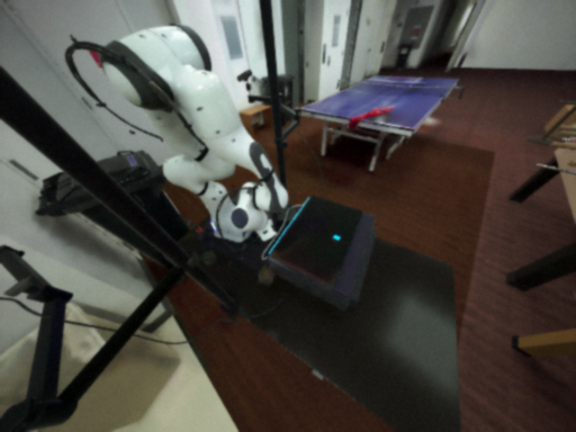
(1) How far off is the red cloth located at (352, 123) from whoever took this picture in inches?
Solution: 82.2 inches
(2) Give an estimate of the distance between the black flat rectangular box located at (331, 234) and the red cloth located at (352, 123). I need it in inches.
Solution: 78.1 inches
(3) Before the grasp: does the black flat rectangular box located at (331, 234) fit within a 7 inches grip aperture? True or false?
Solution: False
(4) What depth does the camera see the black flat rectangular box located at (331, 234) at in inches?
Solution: 25.6 inches
